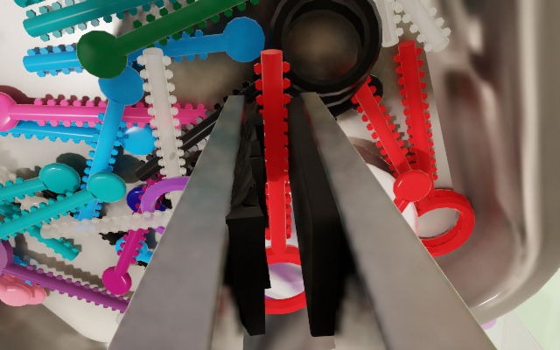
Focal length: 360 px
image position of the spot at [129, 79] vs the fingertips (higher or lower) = higher
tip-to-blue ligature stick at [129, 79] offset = left 3.5 cm, up 1.1 cm, forward 1.2 cm
